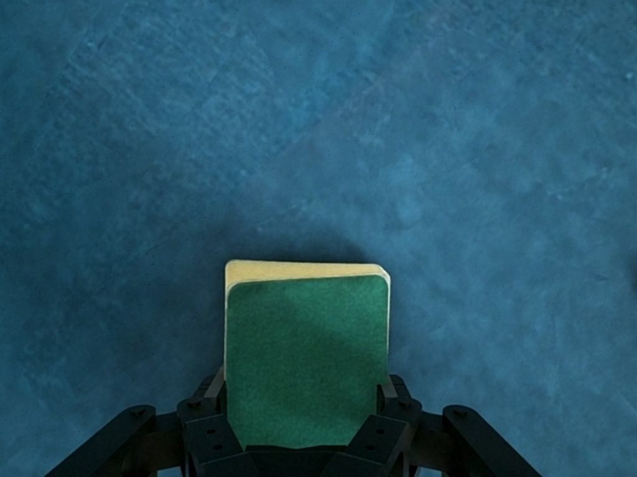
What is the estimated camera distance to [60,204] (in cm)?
20.5

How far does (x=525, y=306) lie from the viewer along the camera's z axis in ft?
0.707

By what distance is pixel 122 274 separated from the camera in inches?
8.20

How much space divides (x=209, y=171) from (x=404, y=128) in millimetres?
99

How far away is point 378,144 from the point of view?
207 mm

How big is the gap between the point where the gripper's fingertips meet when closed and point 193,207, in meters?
0.102

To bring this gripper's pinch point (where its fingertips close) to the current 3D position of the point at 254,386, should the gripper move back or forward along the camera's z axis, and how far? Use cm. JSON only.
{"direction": "back", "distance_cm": 2.5}

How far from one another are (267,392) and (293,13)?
175 mm

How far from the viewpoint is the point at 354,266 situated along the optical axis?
18.8 cm

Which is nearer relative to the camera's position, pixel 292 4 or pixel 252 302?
pixel 252 302

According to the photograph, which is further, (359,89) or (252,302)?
(359,89)

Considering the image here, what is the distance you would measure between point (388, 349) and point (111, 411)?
14.6 centimetres

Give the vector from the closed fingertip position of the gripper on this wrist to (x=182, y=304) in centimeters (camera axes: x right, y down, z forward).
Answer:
(-6.2, -3.5, 1.6)

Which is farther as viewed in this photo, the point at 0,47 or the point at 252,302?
the point at 0,47

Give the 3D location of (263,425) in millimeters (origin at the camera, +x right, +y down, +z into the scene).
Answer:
(-23, 77, 171)

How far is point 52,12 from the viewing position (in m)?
0.197

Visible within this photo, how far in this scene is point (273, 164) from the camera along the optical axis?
0.206 metres

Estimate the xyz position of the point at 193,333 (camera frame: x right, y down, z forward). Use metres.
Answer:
(-0.064, 0.048, 0.212)

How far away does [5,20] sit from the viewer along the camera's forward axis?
19.7 cm

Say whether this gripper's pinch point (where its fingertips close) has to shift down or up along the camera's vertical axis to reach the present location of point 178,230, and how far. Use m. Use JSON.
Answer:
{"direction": "up", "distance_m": 0.073}

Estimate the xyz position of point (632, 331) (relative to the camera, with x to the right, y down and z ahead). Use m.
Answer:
(0.165, 0.049, 0.218)

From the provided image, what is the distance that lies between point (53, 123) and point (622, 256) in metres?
0.294

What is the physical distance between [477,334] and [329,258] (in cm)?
8.7

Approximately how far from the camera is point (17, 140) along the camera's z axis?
0.202 m

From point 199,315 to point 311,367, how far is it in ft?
0.238
